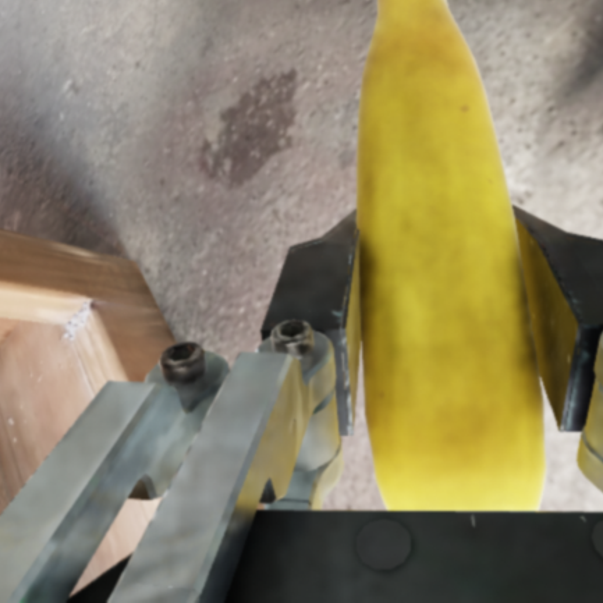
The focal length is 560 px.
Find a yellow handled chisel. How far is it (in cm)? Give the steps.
Position in the image: (415, 124)
Edges: (356, 228), (515, 220)
Size in pixels = sqrt((515 - 356)**2 + (228 - 220)**2) = 159 px
Real size ~ 3.0 cm
Depth = focal length * real size / size in pixels = 560 * 3.0 / 159 = 10.6 cm
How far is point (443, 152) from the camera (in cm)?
11.2
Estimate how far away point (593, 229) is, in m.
0.310
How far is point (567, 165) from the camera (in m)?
0.324
